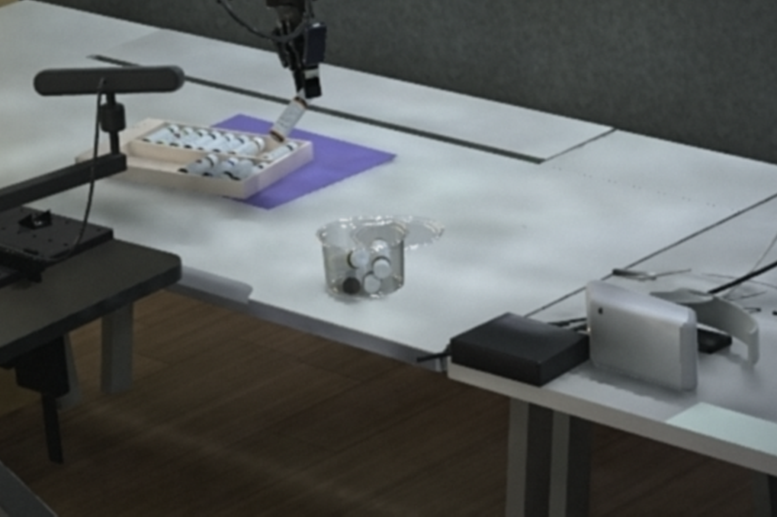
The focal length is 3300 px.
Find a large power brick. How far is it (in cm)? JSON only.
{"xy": [538, 352], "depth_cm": 384.3}
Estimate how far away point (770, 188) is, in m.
4.413
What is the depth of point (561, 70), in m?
4.757
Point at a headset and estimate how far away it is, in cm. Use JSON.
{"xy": [667, 340], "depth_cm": 377.3}
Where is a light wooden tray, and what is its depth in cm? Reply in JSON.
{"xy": [148, 157], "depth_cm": 467.9}
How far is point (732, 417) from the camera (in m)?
3.707
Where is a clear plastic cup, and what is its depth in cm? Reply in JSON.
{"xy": [368, 276], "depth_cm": 411.1}
